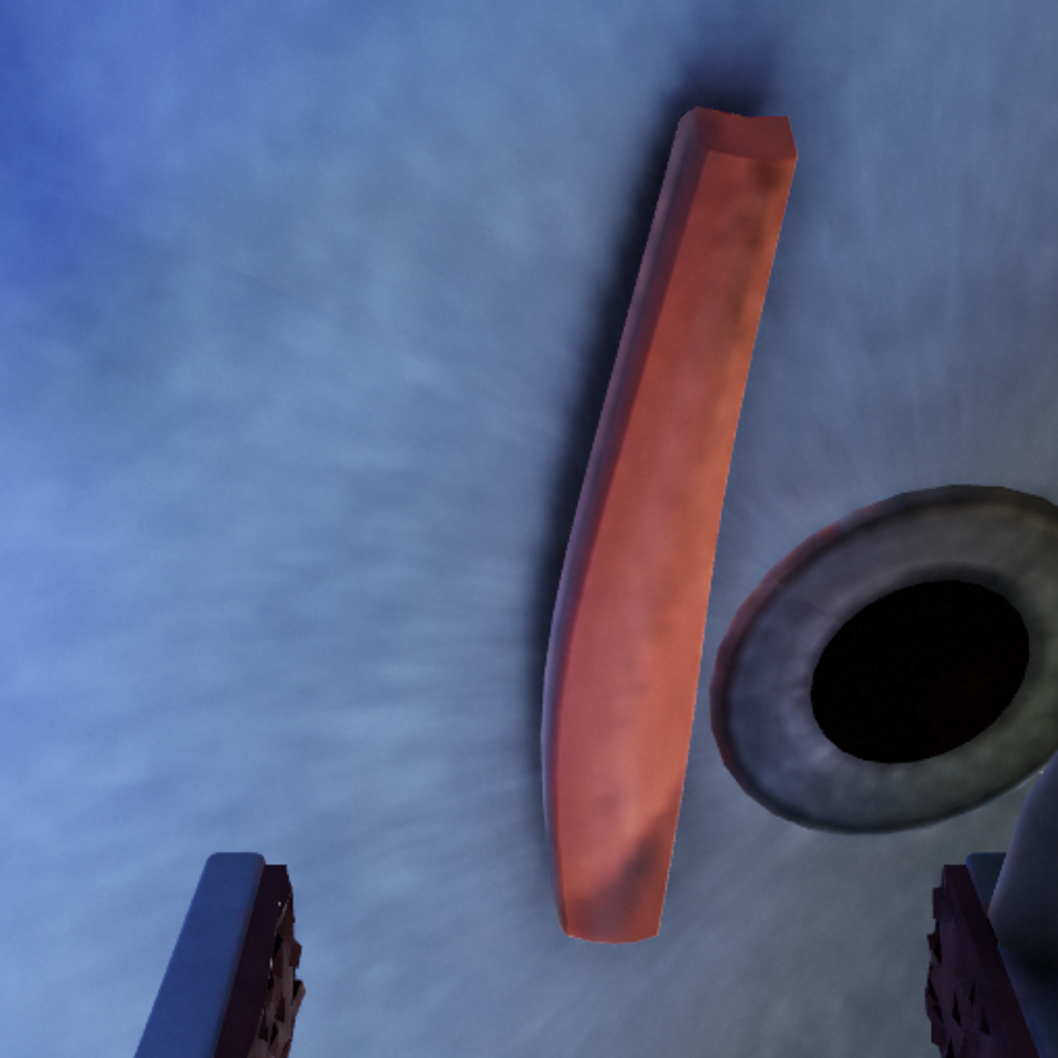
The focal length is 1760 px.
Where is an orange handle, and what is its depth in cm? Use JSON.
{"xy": [693, 308], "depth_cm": 19.8}
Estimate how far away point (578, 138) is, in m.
0.20
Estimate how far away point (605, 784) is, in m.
0.24
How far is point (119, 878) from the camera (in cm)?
24.3
